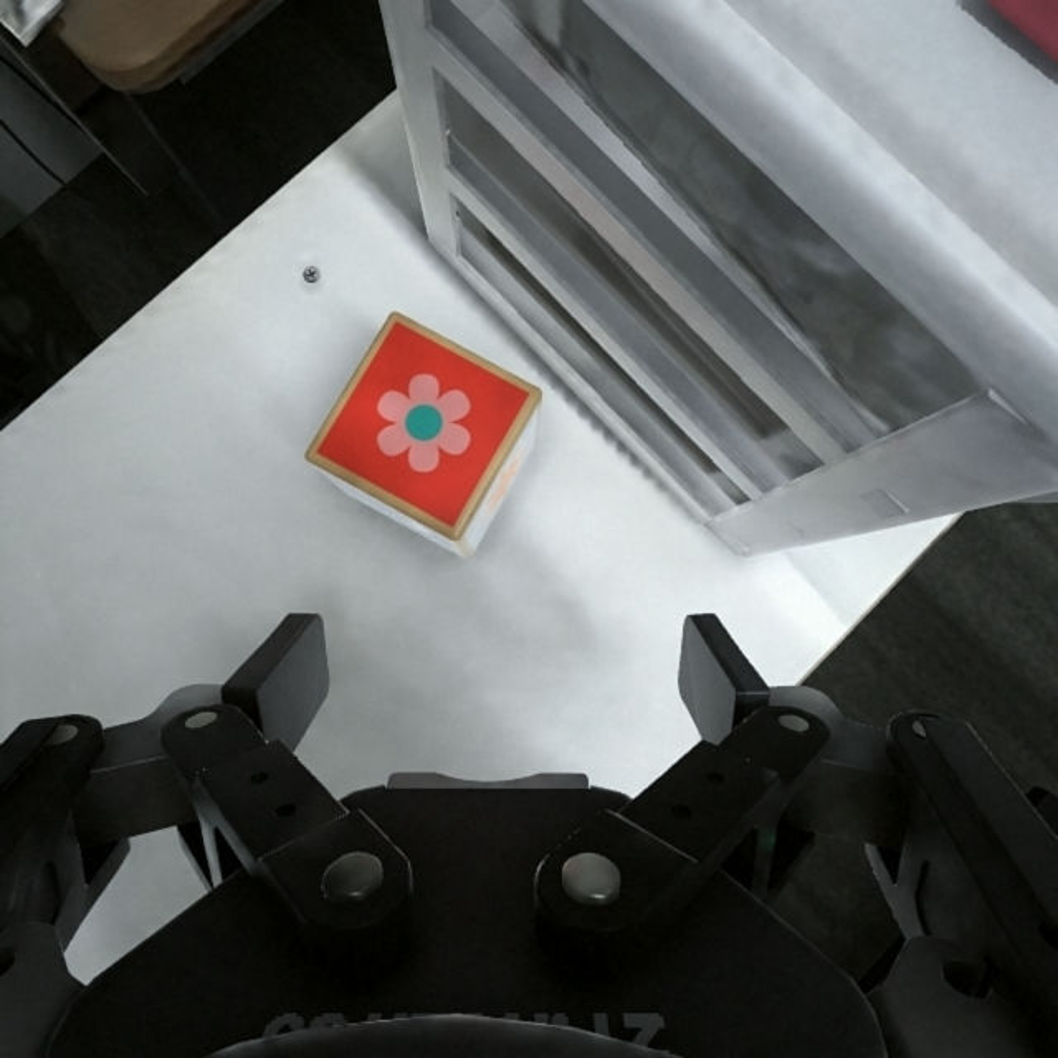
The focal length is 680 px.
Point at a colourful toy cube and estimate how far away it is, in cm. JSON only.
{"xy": [450, 412], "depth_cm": 22.0}
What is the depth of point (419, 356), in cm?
22.2
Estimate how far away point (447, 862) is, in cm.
8.6
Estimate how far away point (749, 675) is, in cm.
12.9
